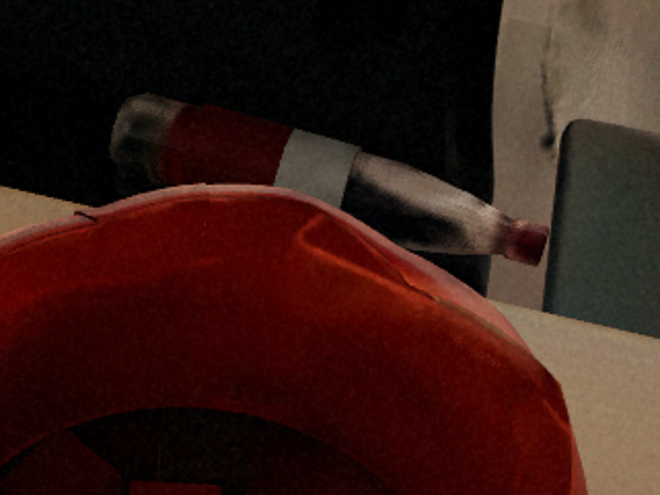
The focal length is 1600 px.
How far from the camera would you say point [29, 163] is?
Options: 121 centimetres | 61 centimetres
121 centimetres
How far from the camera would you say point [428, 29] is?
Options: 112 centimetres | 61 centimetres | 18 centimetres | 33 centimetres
112 centimetres
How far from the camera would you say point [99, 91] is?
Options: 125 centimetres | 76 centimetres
125 centimetres
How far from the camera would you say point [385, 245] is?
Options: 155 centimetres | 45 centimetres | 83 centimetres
45 centimetres
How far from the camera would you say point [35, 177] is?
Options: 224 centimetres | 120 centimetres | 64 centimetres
120 centimetres
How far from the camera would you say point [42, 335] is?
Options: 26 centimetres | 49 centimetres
49 centimetres
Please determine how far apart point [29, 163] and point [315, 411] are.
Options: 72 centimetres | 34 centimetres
72 centimetres
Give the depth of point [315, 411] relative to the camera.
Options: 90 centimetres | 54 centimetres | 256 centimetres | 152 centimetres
54 centimetres
